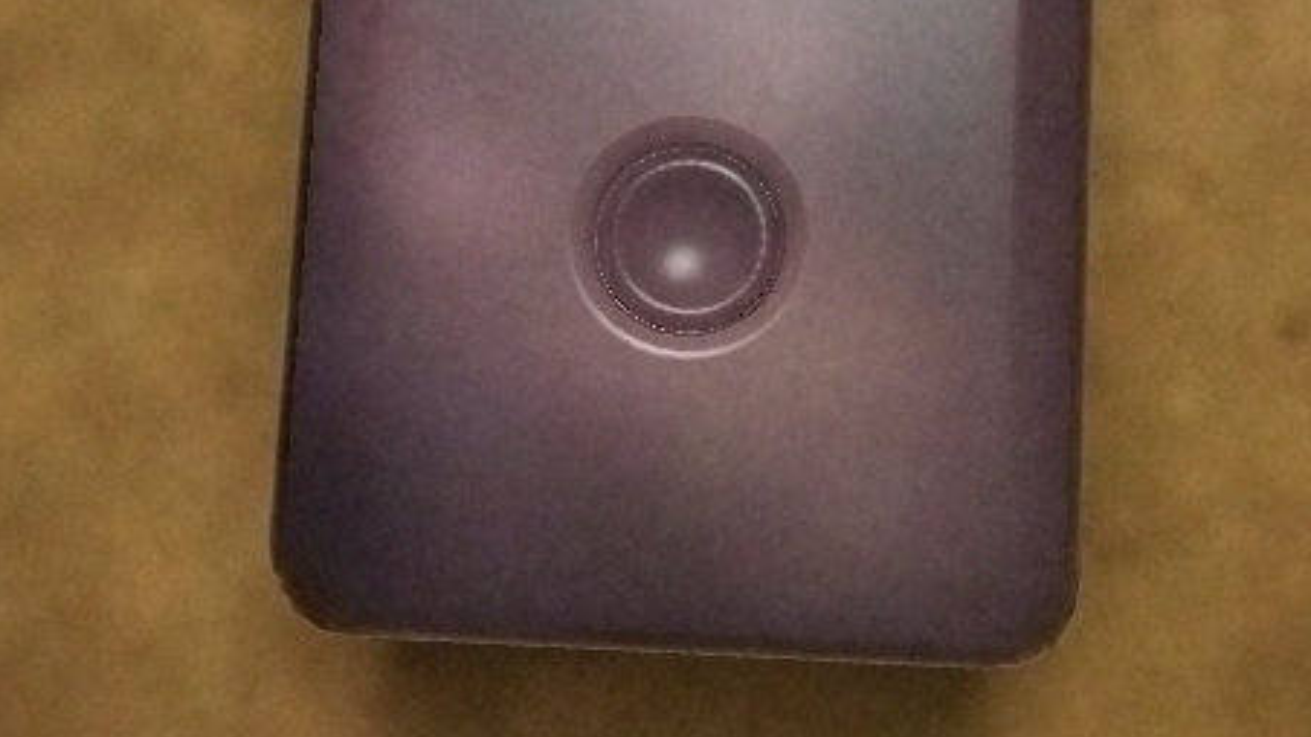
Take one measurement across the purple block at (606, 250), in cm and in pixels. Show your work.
Actual size ≈ 3.5 cm
Edge pixels: (293, 236), (1087, 273)
Size in the image = sqrt((1087 - 293)^2 + (273 - 236)^2) = 795 px
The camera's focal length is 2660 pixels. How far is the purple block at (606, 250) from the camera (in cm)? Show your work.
Distance = focal length * actual size / size in the image = 2660 * 3.5 / 795 = 11.7 cm
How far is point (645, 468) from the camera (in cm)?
11.4
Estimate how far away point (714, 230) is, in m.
0.118
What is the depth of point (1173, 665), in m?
0.148
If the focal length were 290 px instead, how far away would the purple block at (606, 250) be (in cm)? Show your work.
Distance = focal length * actual size / size in the image = 290 * 3.5 / 795 = 1.3 cm
